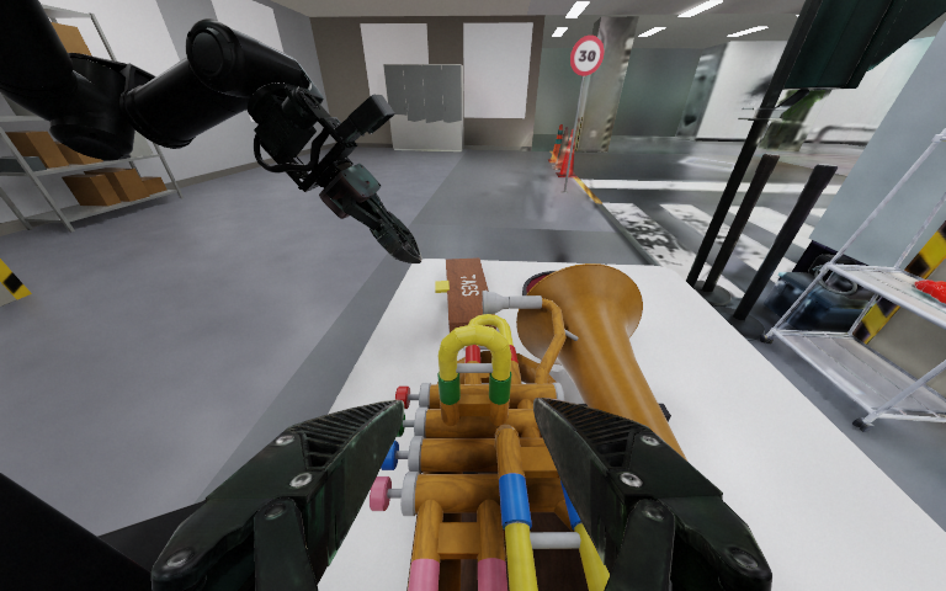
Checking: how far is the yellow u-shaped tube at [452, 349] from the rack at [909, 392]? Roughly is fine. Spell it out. one hundred eighty-eight centimetres
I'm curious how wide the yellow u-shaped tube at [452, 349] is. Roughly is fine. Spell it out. four centimetres
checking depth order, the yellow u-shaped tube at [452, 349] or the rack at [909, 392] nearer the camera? the yellow u-shaped tube
